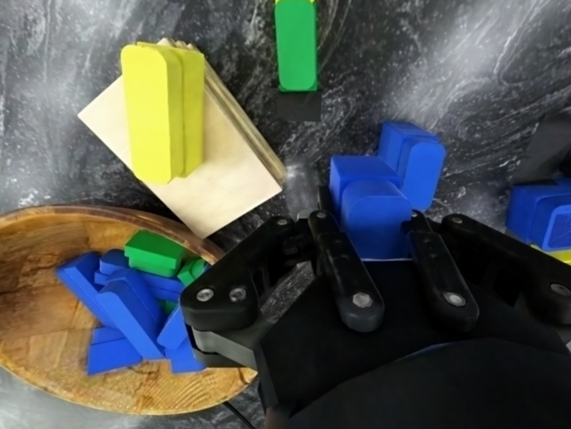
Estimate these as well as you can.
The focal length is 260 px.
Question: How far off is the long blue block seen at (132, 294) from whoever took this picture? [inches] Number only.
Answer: 12.9

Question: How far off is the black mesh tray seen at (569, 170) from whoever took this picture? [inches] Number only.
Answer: 12.0

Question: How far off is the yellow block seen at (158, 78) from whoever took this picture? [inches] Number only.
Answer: 6.6

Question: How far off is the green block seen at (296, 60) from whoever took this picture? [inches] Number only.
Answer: 7.8

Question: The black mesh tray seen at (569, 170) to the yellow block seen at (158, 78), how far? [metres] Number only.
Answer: 0.423

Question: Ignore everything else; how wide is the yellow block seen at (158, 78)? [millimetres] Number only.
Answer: 62

